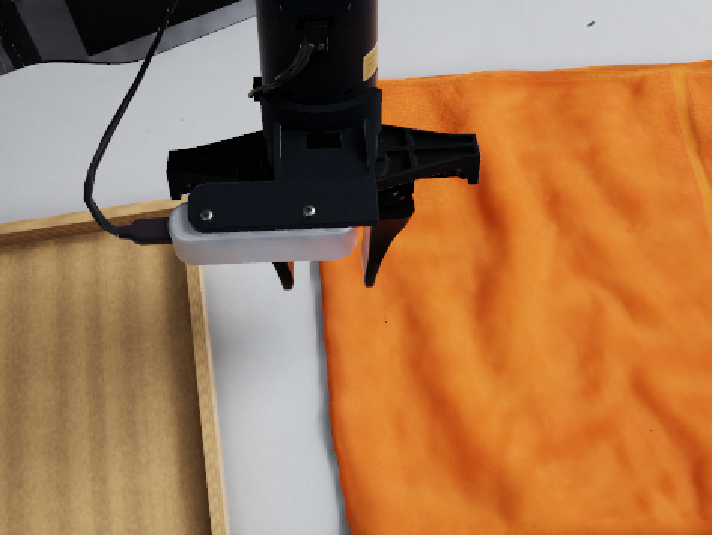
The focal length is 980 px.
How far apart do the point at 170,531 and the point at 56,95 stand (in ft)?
1.09

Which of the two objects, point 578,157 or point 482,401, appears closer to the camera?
point 482,401

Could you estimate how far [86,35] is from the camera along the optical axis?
46.15 inches

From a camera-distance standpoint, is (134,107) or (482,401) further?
(134,107)

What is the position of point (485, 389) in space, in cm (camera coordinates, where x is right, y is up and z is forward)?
(7.9, -7.4, 60.0)

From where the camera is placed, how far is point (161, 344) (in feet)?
2.03

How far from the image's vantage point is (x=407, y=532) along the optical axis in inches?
21.90

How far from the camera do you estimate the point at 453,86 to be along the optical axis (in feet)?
2.27

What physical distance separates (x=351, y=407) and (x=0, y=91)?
0.36 metres

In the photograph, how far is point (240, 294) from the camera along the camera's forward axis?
0.64m

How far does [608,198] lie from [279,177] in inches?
11.74

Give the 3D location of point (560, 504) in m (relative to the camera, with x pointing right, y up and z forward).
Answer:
(0.117, -0.136, 0.567)

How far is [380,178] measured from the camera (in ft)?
1.63

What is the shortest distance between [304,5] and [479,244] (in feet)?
0.87

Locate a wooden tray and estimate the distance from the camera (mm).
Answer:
[208, 404], 585 mm

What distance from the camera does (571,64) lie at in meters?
0.71

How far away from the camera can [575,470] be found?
58.3 centimetres

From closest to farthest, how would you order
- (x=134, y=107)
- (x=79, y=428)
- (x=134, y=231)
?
1. (x=134, y=231)
2. (x=79, y=428)
3. (x=134, y=107)
